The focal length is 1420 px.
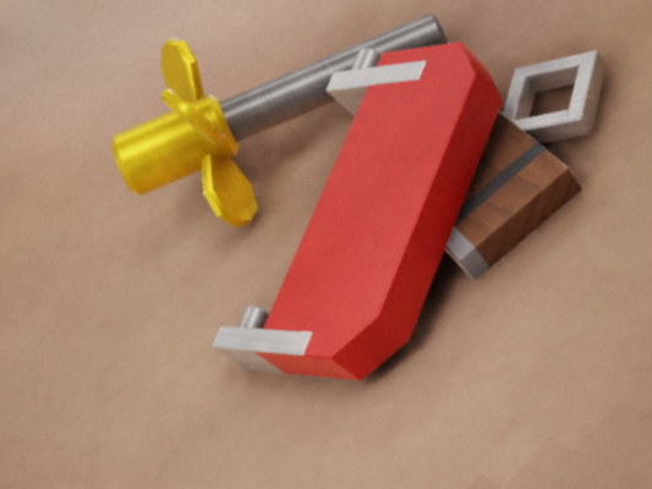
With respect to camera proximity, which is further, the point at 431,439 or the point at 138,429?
the point at 138,429

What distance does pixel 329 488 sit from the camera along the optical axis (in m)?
0.256

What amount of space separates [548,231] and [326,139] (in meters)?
0.075

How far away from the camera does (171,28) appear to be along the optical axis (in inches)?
15.80

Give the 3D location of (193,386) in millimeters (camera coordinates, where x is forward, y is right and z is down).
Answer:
(296, -27, 30)

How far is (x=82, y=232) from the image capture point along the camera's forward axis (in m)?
0.358

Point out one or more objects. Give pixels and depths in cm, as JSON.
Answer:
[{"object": "propeller", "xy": [187, 152], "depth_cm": 31.4}, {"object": "brown block", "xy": [483, 230], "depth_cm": 26.6}]

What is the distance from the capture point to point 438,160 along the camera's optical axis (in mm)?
268

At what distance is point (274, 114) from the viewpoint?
12.43 inches

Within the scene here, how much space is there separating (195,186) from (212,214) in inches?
0.57

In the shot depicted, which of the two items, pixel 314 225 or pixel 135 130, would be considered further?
pixel 135 130

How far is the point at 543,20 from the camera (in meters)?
0.309

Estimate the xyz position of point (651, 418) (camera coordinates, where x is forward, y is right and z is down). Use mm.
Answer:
(227, 52, 28)

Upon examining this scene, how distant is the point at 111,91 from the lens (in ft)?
1.304

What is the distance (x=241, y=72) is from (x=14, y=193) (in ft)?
0.247

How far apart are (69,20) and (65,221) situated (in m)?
0.100

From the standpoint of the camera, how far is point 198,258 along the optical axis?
1.062ft

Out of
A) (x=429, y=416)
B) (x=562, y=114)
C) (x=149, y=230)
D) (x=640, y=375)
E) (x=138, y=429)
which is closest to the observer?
(x=640, y=375)
